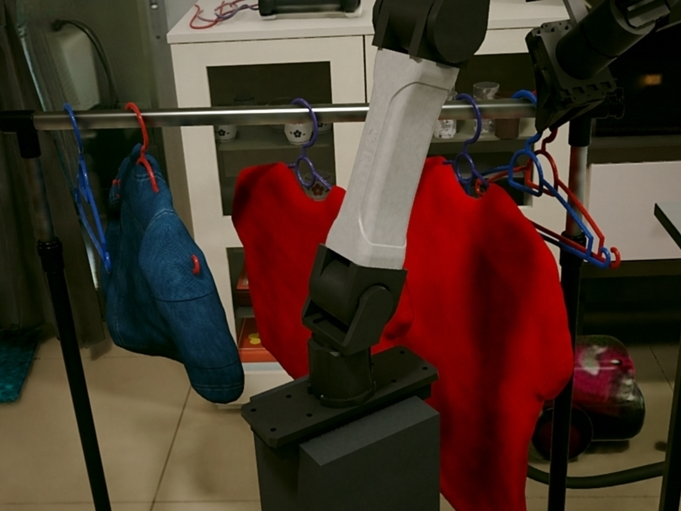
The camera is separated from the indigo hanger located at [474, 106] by 1.15 metres.
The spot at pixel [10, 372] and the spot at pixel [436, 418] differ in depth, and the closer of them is the spot at pixel [436, 418].
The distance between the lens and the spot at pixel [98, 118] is 1.20 metres.
